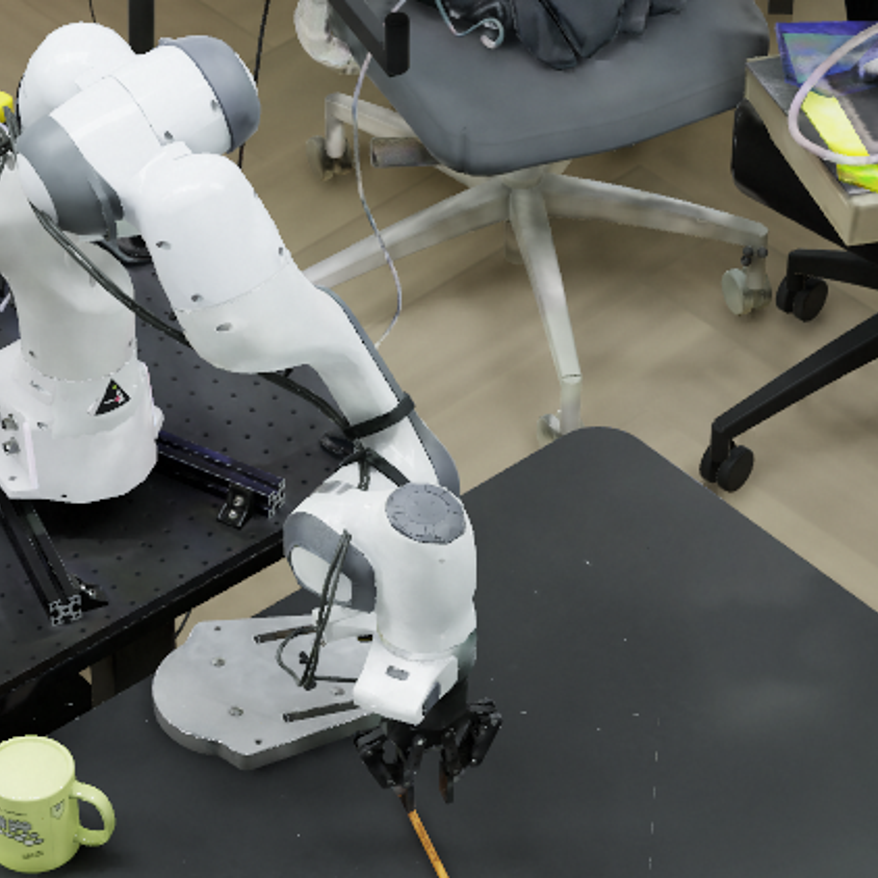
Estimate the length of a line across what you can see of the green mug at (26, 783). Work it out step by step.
True span ≈ 12.6 cm
Endpoints: (4, 740), (67, 860)
Span in the image = sqrt((67 - 4)^2 + (860 - 740)^2) = 136 px
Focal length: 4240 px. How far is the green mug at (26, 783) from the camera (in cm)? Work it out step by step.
Depth = focal length * true span / span in the image = 4240 * 12.6 / 136 = 392.8 cm
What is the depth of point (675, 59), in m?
5.23
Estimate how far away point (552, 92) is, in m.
5.18
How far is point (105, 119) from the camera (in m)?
3.57
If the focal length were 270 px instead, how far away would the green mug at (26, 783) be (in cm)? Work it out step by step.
Depth = focal length * true span / span in the image = 270 * 12.6 / 136 = 25.0 cm
